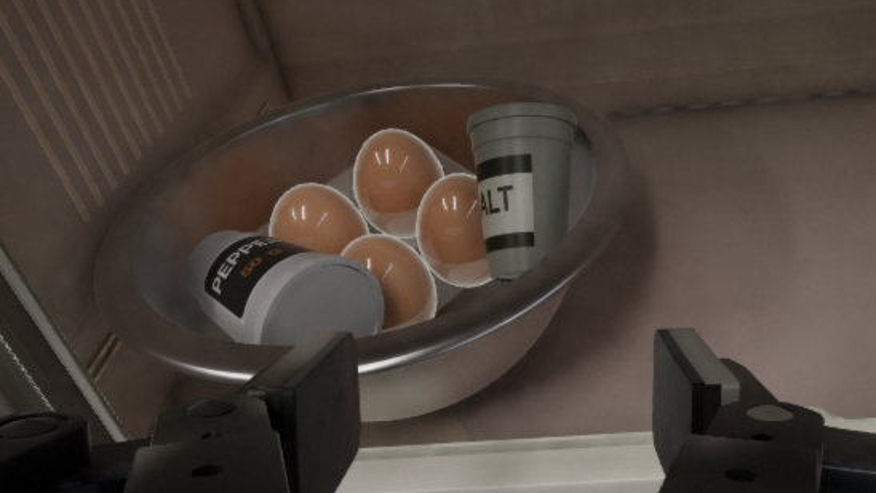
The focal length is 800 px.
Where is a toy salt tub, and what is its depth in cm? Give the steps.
Pixel: (539, 157)
Opposite edges: (479, 196), (570, 182)
Apparent span = sqrt((570 - 479)**2 + (196 - 182)**2) = 92 px
True span ~ 3.4 cm
Distance from the camera = focal length * true span / apparent span = 800 * 3.4 / 92 = 29.6 cm
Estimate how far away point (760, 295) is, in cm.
33.1
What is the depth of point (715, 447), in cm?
7.3
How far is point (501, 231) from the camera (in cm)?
28.7
